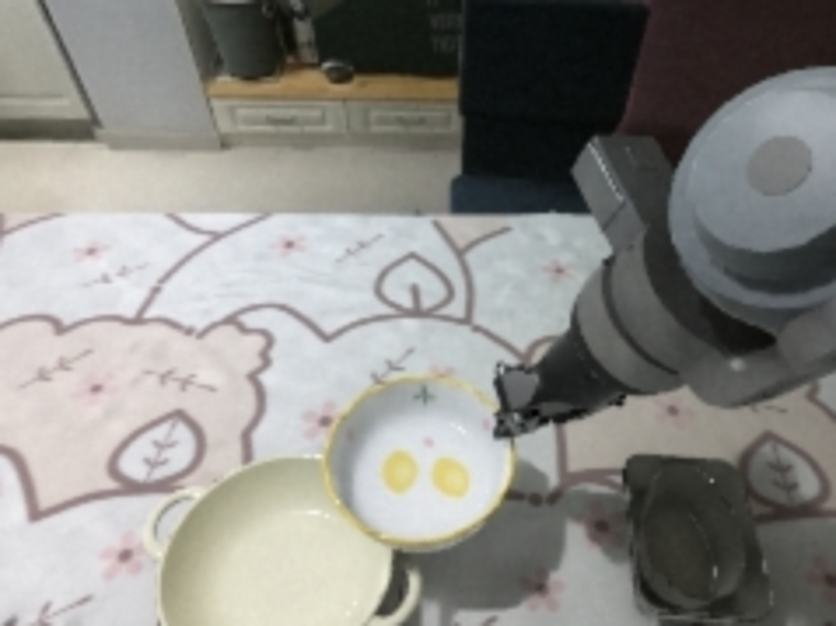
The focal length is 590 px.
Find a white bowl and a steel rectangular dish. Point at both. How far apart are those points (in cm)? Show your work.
White bowl: at (424, 452), depth ≈ 48.4 cm
Steel rectangular dish: at (750, 606), depth ≈ 46.1 cm
Offset in the image plane ≈ 28.3 cm
Depth offset = 48.4 - 46.1 = 2.3 cm
Distance = √(offset in the image plane² + depth offset²) = √(28.3² + 2.3²) = 28.4 cm
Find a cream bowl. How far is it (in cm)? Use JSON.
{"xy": [225, 578], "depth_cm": 47.6}
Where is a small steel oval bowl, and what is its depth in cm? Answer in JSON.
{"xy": [683, 519], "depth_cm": 52.6}
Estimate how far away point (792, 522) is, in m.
0.541
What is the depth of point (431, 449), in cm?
48.7
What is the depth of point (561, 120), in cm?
132.9
